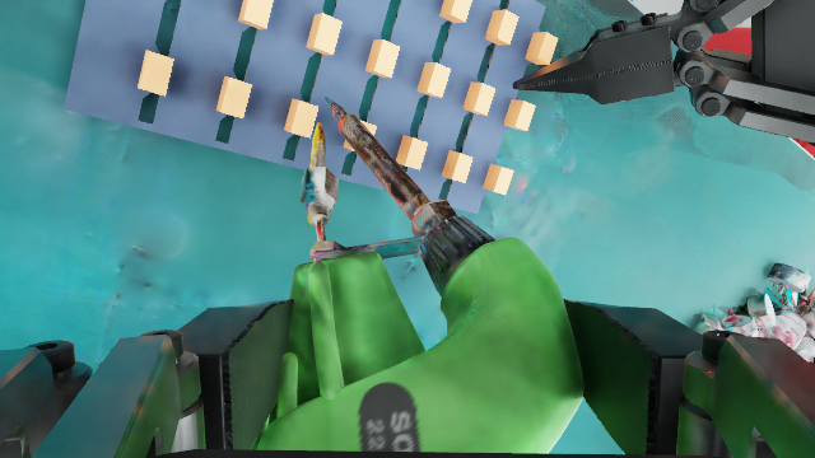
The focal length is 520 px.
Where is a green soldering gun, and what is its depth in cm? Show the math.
Location: (341, 349)
Endpoints: (293, 274), (570, 326)
Apparent size = sqrt((570 - 293)^2 + (326 - 274)^2) = 282 px
Real size: about 6.6 cm
Depth = focal length * real size / apparent size = 520 * 6.6 / 282 = 12.2 cm
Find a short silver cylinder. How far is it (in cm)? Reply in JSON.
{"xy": [793, 276], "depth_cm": 38.0}
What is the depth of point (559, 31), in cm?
23.9
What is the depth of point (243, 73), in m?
0.18
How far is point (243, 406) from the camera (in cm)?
8.6
